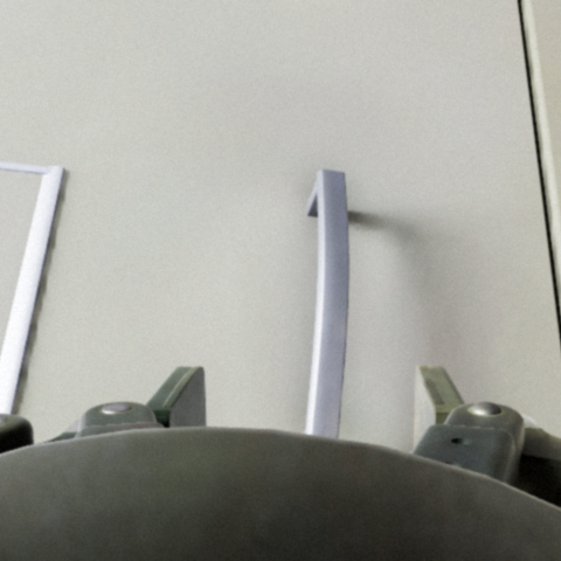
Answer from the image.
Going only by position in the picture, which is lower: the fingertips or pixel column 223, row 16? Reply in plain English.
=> The fingertips are lower in the picture.
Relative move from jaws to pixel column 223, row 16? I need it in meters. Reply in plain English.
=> 0.038 m left, 0.117 m up and 0.145 m forward to reach pixel column 223, row 16.
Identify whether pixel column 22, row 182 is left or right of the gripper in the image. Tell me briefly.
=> Pixel column 22, row 182? left.
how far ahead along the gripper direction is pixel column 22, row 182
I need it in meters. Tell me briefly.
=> 0.086 m.
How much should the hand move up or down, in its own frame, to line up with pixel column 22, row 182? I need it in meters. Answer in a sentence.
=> For the arm to point straight at pixel column 22, row 182, its up/down shift in the tool frame is 0.051 m up.
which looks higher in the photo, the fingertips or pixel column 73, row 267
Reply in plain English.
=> In the photo, pixel column 73, row 267 appears higher than the fingertips.
